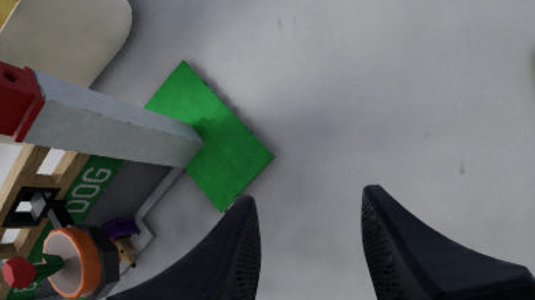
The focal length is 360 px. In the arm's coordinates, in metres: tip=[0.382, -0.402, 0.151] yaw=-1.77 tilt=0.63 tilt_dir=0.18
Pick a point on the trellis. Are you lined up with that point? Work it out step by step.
Trellis: pixel (6, 202)
Where the gripper would land if lowered vertically: (359, 202)
Gap right in the picture ≈ -0.193 m
Gap up in the picture ≈ 0.006 m
Picture right, in the arm's axes = (cos(yaw), sin(yaw)) = (cos(-1.77), sin(-1.77)) = (-0.198, -0.980)
Picture up, in the arm's axes = (-sin(yaw), cos(yaw)) = (0.980, -0.198)
Move = gap right · picture right + gap up · picture up = -0.193 · (-0.198, -0.980) + 0.006 · (0.980, -0.198) = (0.044, 0.188) m
New position = tip + move = (0.382, -0.402) + (0.044, 0.188) = (0.426, -0.214) m
Length of the move = √(0.044² + 0.188²) = 0.193 m
Lined up (within 0.02 m)? 0.193 ≥ 0.02, so no
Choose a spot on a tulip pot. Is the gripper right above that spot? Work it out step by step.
Tulip pot: pixel (76, 251)
Where the gripper would land if lowered vertically: (359, 202)
Gap right in the picture ≈ -0.149 m
Gap up in the picture ≈ -0.023 m
Picture right, in the arm's axes = (cos(yaw), sin(yaw)) = (cos(-1.77), sin(-1.77)) = (-0.198, -0.980)
Picture up, in the arm's axes = (-sin(yaw), cos(yaw)) = (0.980, -0.198)
Move = gap right · picture right + gap up · picture up = -0.149 · (-0.198, -0.980) + (-0.023) · (0.980, -0.198) = (0.007, 0.151) m
New position = tip + move = (0.382, -0.402) + (0.007, 0.151) = (0.389, -0.251) m
Length of the move = √(0.007² + 0.151²) = 0.151 m
Lined up (within 0.02 m)? 0.151 ≥ 0.02, so no
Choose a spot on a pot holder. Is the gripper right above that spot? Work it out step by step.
Pot holder: pixel (111, 262)
Where the gripper would land if lowered vertically: (359, 202)
Gap right in the picture ≈ -0.141 m
Gap up in the picture ≈ -0.031 m
Picture right, in the arm's axes = (cos(yaw), sin(yaw)) = (cos(-1.77), sin(-1.77)) = (-0.198, -0.980)
Picture up, in the arm's axes = (-sin(yaw), cos(yaw)) = (0.980, -0.198)
Move = gap right · picture right + gap up · picture up = -0.141 · (-0.198, -0.980) + (-0.031) · (0.980, -0.198) = (-0.002, 0.144) m
New position = tip + move = (0.382, -0.402) + (-0.002, 0.144) = (0.380, -0.258) m
Length of the move = √((-0.002)² + 0.144²) = 0.144 m
Lined up (within 0.02 m)? 0.144 ≥ 0.02, so no
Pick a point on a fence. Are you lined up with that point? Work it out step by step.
Fence: pixel (174, 122)
Where the gripper would land if lowered vertically: (359, 202)
Gap right in the picture ≈ -0.137 m
Gap up in the picture ≈ 0.070 m
Picture right, in the arm's axes = (cos(yaw), sin(yaw)) = (cos(-1.77), sin(-1.77)) = (-0.198, -0.980)
Picture up, in the arm's axes = (-sin(yaw), cos(yaw)) = (0.980, -0.198)
Move = gap right · picture right + gap up · picture up = -0.137 · (-0.198, -0.980) + 0.070 · (0.980, -0.198) = (0.096, 0.120) m
New position = tip + move = (0.382, -0.402) + (0.096, 0.120) = (0.478, -0.282) m
Length of the move = √(0.096² + 0.120²) = 0.154 m
Lined up (within 0.02 m)? 0.154 ≥ 0.02, so no
